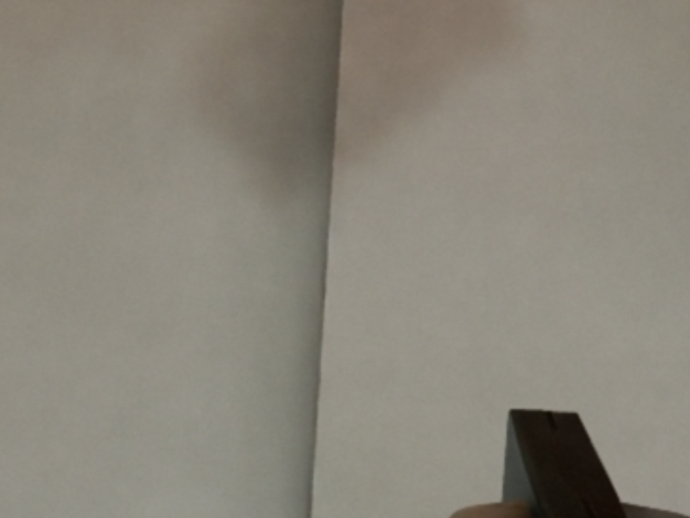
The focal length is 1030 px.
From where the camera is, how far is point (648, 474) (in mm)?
453

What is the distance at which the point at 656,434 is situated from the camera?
46.6 cm

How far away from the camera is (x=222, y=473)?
0.49 meters

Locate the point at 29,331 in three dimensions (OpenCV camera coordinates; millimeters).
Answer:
(-163, 37, 533)

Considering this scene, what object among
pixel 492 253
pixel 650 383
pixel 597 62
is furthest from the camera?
pixel 597 62

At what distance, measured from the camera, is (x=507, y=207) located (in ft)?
1.80

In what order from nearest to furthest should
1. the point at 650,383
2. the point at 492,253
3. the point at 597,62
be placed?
the point at 650,383 < the point at 492,253 < the point at 597,62

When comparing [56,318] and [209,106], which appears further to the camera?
[209,106]

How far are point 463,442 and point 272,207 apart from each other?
201mm

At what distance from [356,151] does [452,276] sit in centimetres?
9.8

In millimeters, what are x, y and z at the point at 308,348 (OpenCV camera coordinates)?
(-19, 47, 536)

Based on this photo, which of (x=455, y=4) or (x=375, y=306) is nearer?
(x=375, y=306)

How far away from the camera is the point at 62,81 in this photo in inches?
25.68

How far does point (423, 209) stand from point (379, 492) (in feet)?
0.54

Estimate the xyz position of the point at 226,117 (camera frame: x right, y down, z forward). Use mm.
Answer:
(-74, -88, 640)

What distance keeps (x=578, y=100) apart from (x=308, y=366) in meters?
0.23

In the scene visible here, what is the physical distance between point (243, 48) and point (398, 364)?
0.950 ft

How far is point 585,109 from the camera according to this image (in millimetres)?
601

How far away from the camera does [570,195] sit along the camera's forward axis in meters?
0.56

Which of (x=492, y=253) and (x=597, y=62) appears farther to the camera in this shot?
(x=597, y=62)

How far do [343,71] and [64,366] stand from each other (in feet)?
0.77

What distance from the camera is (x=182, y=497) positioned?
1.575 ft

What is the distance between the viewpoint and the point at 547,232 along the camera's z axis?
1.770 ft
